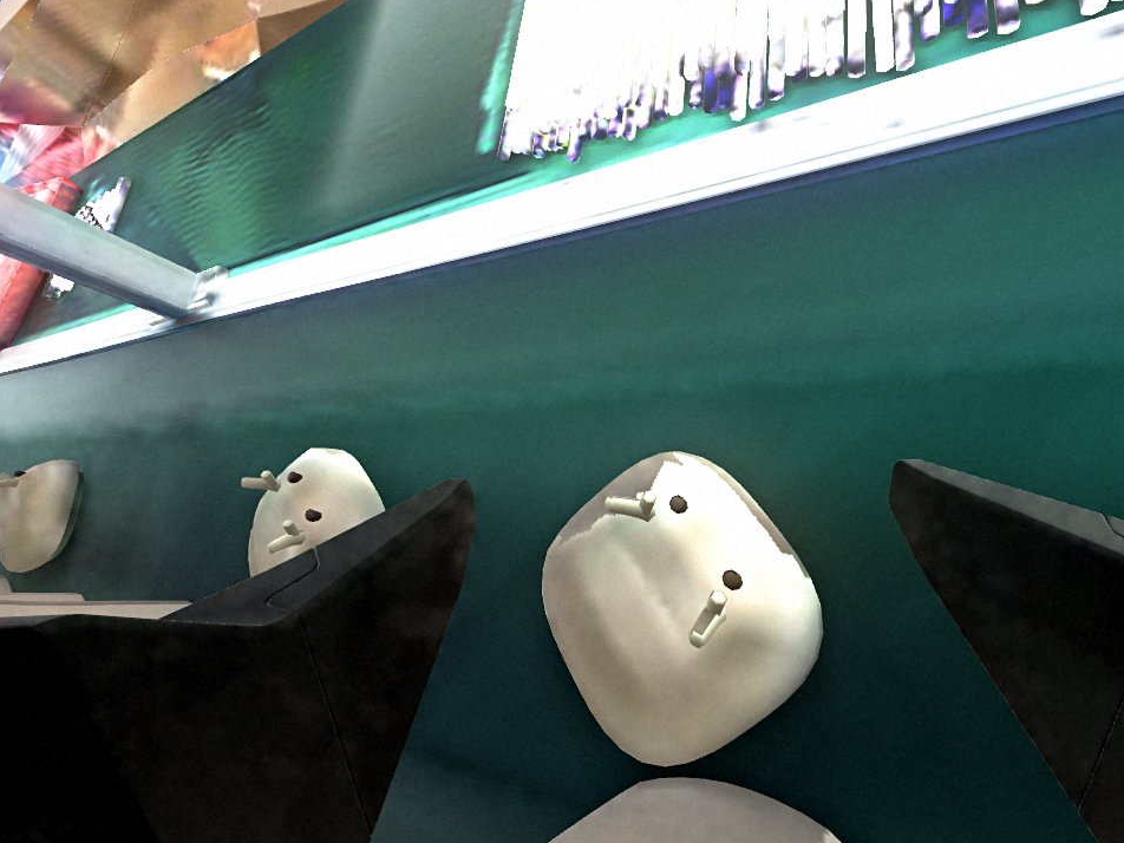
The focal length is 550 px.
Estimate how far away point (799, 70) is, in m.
0.254
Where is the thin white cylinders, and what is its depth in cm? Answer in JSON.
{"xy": [589, 17], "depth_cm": 32.1}
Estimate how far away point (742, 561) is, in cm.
18.2
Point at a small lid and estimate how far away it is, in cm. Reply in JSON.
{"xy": [704, 653], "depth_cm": 17.5}
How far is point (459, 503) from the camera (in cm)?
10.2
